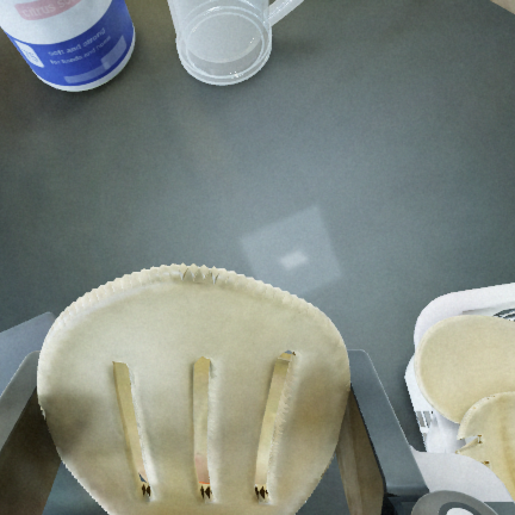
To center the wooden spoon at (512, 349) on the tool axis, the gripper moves 165 millimeters to the right and 87 millimeters down.
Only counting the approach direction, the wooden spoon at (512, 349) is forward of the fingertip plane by 143 millimeters.
